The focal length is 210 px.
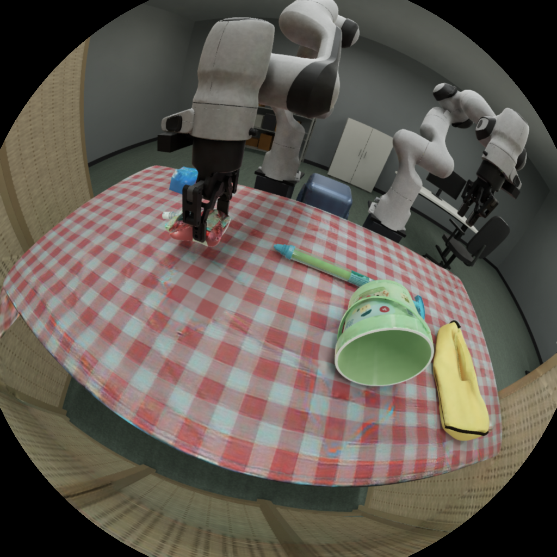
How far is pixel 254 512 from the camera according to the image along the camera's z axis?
1.379ft

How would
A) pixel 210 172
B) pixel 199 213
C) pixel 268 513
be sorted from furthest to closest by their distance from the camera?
1. pixel 268 513
2. pixel 199 213
3. pixel 210 172

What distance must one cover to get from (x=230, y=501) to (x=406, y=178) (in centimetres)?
139.5

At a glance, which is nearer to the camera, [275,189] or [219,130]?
[219,130]

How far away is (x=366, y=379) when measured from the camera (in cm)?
29.7

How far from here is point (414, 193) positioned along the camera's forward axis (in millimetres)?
632

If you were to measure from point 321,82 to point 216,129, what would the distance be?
151 millimetres

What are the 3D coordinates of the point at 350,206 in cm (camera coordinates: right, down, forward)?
(29.4, -29.4, 80.3)

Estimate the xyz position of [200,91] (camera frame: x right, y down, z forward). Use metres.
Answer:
(-0.093, -0.222, 0.170)

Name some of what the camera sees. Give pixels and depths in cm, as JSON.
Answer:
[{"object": "light green bucket", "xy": [387, 325], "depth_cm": 22.1}, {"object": "green toy water pump", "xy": [312, 259], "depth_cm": 44.2}]

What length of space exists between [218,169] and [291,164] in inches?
23.32

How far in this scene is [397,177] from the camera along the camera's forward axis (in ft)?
2.121

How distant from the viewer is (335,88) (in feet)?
0.660

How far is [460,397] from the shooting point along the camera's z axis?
262 millimetres

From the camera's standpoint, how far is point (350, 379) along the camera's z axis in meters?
0.293

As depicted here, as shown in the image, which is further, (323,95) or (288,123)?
(288,123)

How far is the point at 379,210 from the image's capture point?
74.9 cm

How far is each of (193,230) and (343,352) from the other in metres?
0.301
